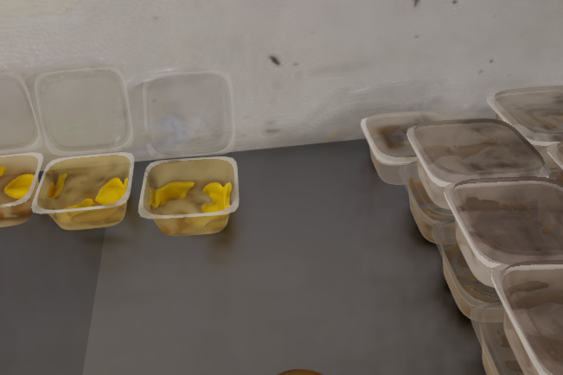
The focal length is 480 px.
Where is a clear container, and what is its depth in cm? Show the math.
Position in the image: (187, 109)
Opposite edges: (144, 117), (234, 111)
Span in the image = sqrt((234 - 144)**2 + (117 - 111)**2) = 90 px
True span ~ 12.7 cm
Distance from the camera = focal length * true span / span in the image = 480 * 12.7 / 90 = 67.7 cm
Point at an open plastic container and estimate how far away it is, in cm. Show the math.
Position in the image: (89, 123)
Opposite edges: (39, 117), (129, 105)
Span in the image = sqrt((129 - 39)**2 + (117 - 105)**2) = 91 px
True span ~ 12.6 cm
Distance from the camera = focal length * true span / span in the image = 480 * 12.6 / 91 = 66.5 cm
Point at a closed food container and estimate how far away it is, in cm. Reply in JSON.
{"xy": [494, 234], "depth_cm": 43.7}
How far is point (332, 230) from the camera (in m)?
0.62
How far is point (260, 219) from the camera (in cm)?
64.3
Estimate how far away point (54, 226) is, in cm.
65.6
